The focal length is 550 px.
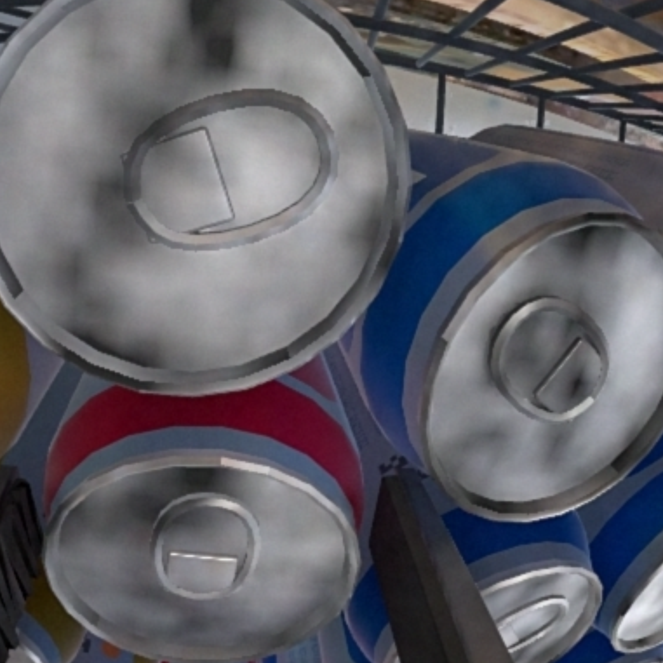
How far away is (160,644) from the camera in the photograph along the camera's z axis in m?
0.095

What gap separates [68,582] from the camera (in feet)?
0.280

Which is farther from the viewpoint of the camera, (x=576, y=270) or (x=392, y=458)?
(x=392, y=458)

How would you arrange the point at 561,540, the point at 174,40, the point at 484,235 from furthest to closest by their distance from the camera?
the point at 561,540, the point at 484,235, the point at 174,40

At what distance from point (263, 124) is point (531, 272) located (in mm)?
43

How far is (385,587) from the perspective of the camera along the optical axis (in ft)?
0.316

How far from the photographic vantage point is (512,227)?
0.247 ft

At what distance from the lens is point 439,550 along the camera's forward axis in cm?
8.5

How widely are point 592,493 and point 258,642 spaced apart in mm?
71

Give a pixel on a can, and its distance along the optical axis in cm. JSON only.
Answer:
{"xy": [197, 105], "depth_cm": 5.7}

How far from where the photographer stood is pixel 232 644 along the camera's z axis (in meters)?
0.099

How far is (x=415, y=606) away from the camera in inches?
3.15

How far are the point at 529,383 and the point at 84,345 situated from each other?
66mm

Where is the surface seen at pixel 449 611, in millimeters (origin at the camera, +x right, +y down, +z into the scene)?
(19, 41, 73)

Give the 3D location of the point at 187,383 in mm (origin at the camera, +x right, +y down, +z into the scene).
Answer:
(-19, 7, 70)

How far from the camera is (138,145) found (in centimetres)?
5.8

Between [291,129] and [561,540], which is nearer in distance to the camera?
[291,129]

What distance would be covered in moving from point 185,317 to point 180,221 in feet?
0.043
